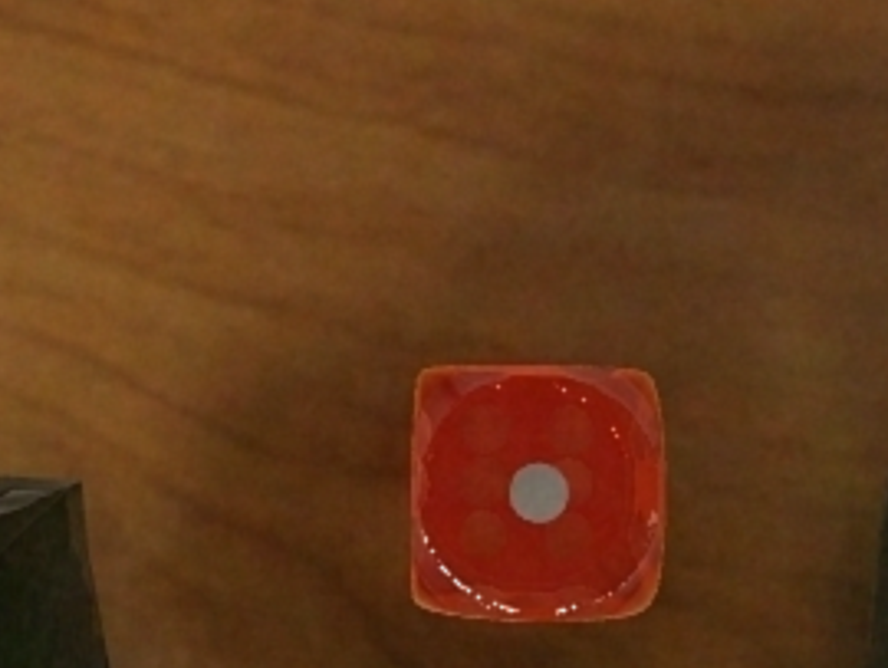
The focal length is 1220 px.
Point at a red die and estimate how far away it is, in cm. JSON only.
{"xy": [494, 442], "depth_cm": 7.5}
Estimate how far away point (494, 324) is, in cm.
9.2
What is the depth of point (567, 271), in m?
0.092
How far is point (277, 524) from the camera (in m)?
0.090
